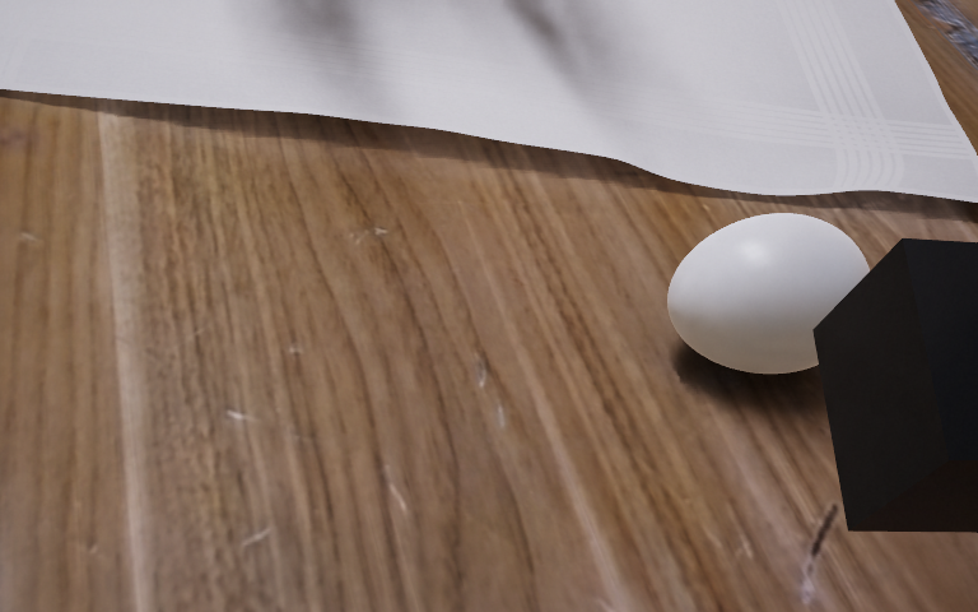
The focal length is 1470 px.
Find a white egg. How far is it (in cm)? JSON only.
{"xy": [712, 305], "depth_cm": 39.2}
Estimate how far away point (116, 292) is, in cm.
39.5
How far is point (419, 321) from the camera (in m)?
0.408
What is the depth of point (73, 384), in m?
0.365
